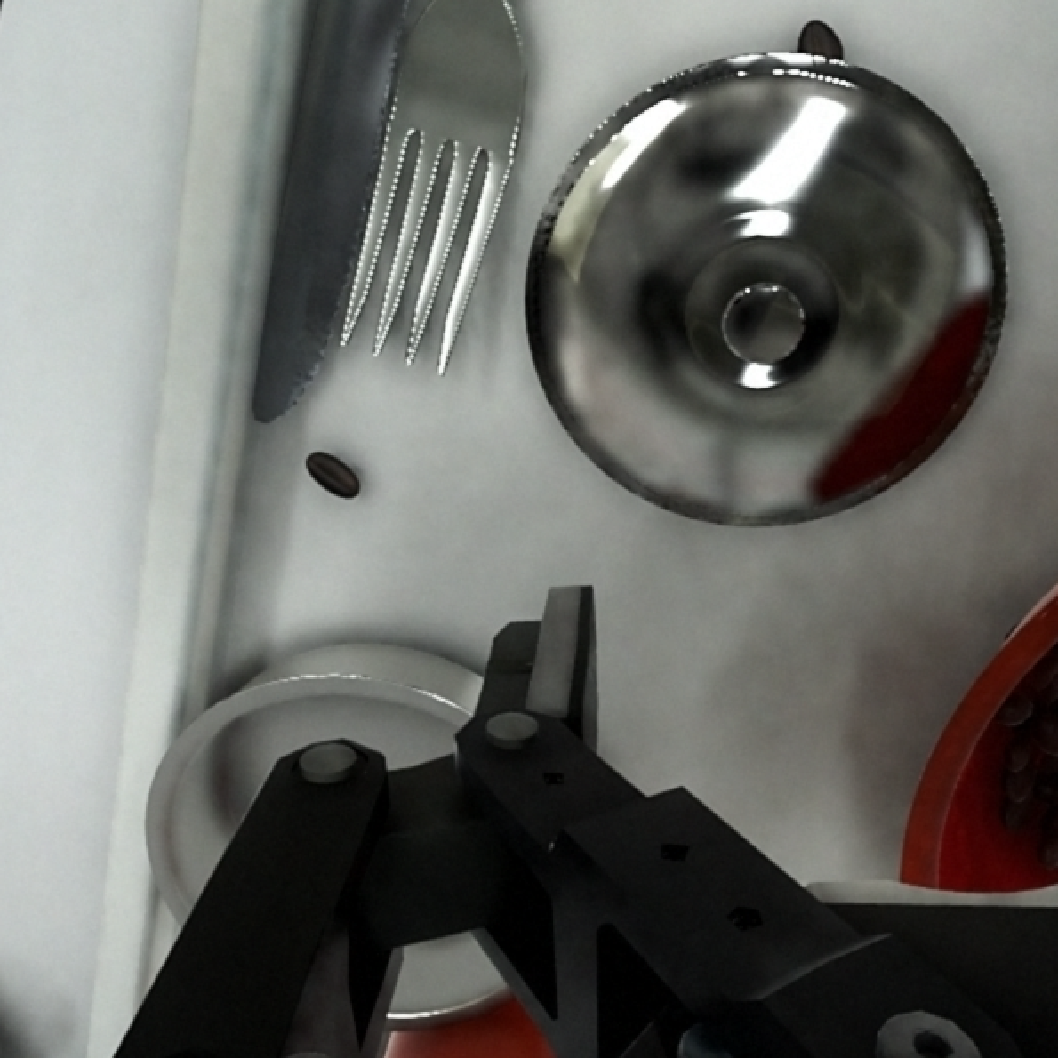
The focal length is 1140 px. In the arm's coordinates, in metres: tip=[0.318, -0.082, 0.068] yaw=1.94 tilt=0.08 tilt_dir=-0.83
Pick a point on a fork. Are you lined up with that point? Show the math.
Fork: at (457, 64)
Where the gripper would land: (790, 466)
Gap right in the image ≈ -0.065 m
Gap up in the image ≈ 0.077 m
Image right, in the arm's axes = (cos(yaw), sin(yaw)) = (cos(1.94), sin(1.94)) = (-0.361, 0.933)
Image up, in the arm's axes = (-sin(yaw), cos(yaw)) = (-0.933, -0.361)
Move = gap right · image right + gap up · image up = -0.065 · (-0.361, 0.933) + 0.077 · (-0.933, -0.361) = (-0.048, -0.088) m
Goal = tip + move = (0.318, -0.082) + (-0.048, -0.088) = (0.270, -0.170) m
Distance to move = √((-0.048)² + (-0.088)²) = 0.100 m
Lined up (within 0.02 m)? 0.100 ≥ 0.02, so no
